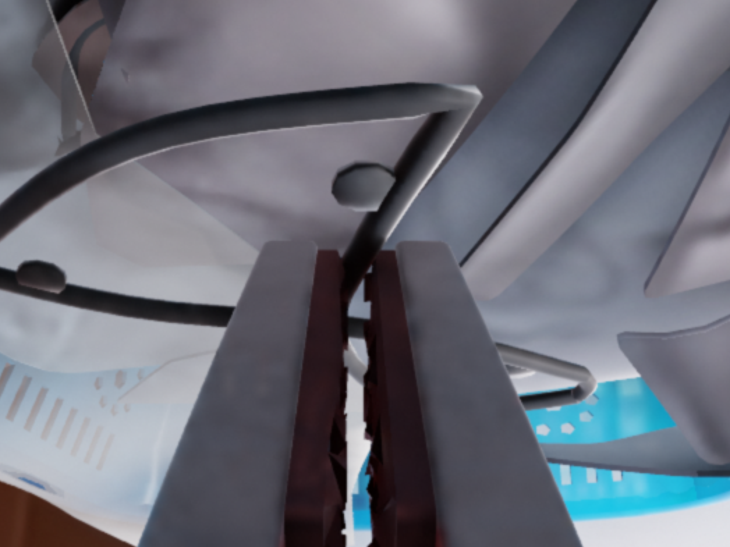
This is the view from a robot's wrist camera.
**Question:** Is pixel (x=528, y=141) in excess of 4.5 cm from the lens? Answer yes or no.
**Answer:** yes

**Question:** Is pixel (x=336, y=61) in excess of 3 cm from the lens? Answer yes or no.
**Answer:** yes

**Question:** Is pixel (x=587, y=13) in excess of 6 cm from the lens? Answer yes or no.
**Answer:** yes

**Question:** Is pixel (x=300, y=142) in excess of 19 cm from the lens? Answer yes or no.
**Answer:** no

